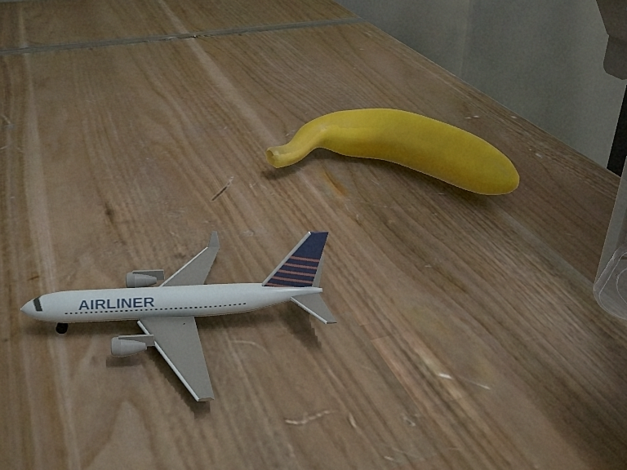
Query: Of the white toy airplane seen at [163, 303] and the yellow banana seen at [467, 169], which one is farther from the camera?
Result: the yellow banana
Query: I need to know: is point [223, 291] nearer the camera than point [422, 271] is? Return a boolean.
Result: true
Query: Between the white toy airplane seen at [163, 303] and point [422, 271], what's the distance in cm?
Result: 14.9 centimetres
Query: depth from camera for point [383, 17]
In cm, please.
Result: 113.4 centimetres
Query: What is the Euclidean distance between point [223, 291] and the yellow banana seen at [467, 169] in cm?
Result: 20.1 centimetres
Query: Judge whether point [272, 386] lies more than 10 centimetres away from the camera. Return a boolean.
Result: true
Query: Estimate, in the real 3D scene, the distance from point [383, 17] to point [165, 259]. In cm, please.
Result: 81.4 centimetres
